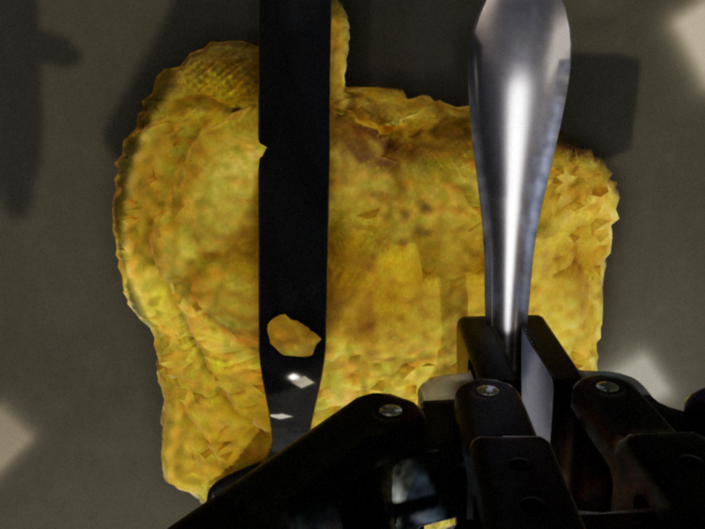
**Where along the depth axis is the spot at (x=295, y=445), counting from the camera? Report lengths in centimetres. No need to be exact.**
Roughly 11 centimetres from the viewpoint.

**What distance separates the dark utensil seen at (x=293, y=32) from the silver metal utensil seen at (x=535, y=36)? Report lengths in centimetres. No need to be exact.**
Estimated: 8 centimetres.

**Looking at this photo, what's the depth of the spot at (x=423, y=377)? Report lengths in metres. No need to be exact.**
Estimated at 0.23 metres.

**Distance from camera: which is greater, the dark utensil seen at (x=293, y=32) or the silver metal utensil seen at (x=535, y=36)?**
The dark utensil is further.

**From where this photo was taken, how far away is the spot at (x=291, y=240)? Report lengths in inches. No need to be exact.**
It's about 8 inches away.

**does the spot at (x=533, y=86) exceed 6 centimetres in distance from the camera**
yes

